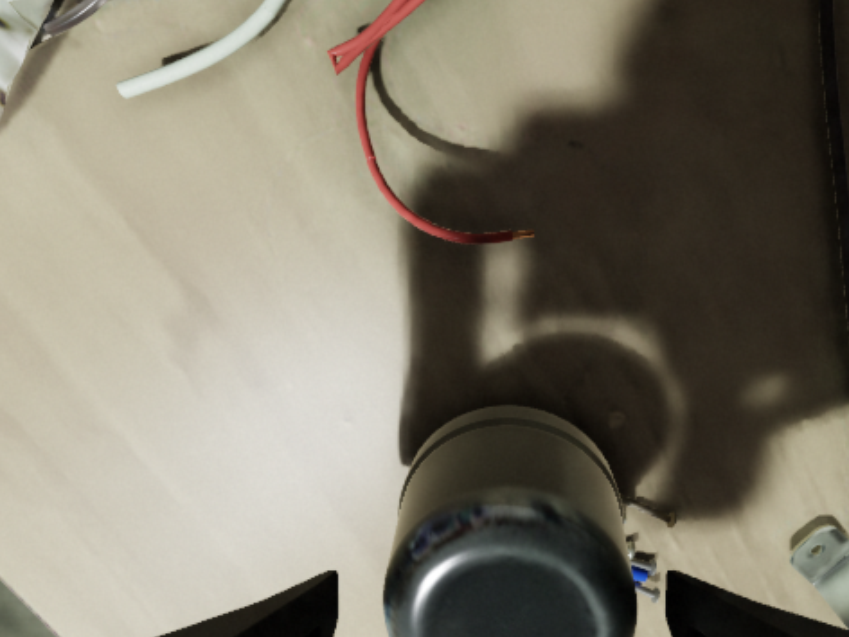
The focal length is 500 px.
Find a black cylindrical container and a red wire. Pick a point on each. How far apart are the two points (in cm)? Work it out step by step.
Black cylindrical container: at (544, 587), depth: about 11.9 cm
Red wire: at (360, 117), depth: about 13.1 cm
Difference across the image: about 12.5 cm
Depth difference = 13.1 - 11.9 = 1.2 cm
Straight-line distance = sqrt(difference across the image^2 + depth difference^2) = sqrt(12.5^2 + 1.2^2) = 12.6 cm
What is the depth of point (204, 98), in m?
0.142
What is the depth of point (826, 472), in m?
0.173
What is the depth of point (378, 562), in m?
0.183
